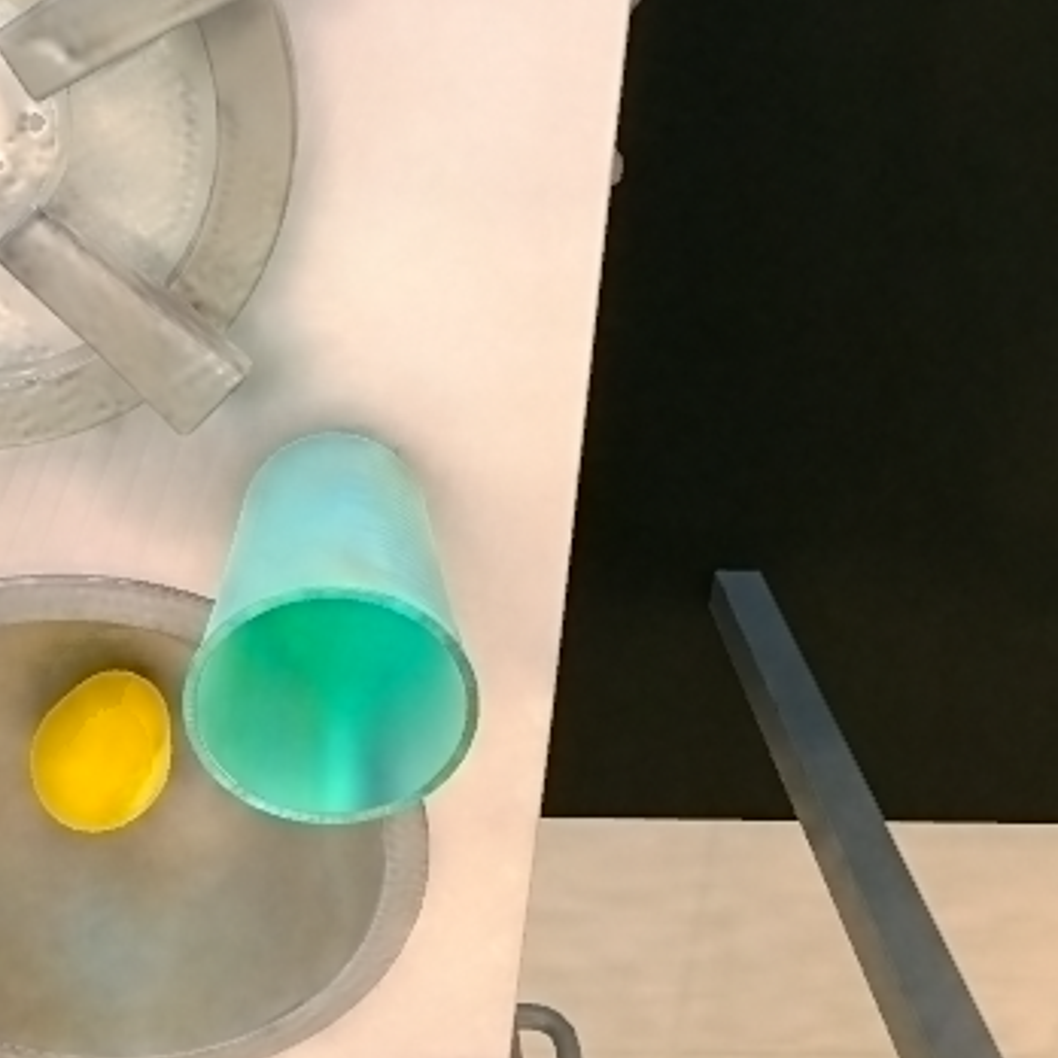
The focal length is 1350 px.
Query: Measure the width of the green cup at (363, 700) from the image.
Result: My estimate is 0.045 m.
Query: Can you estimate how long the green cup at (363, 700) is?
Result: About 0.071 m.
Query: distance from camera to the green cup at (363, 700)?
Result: Its depth is about 0.253 m.
